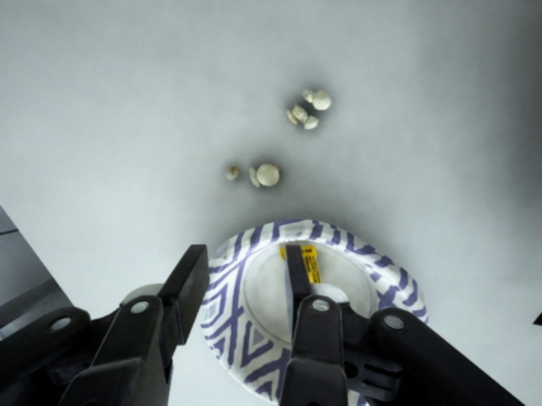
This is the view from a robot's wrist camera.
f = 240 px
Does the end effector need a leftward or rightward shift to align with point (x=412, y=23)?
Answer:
right
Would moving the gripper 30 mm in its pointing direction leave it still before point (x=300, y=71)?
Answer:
yep
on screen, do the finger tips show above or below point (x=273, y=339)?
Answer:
above
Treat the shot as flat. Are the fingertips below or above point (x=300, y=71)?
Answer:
below
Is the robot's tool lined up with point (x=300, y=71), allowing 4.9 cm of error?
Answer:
nope
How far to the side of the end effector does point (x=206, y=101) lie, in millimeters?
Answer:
33 mm left
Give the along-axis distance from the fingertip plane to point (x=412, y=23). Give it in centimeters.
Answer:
5.3 cm
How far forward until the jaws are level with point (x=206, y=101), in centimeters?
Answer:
7.7 cm
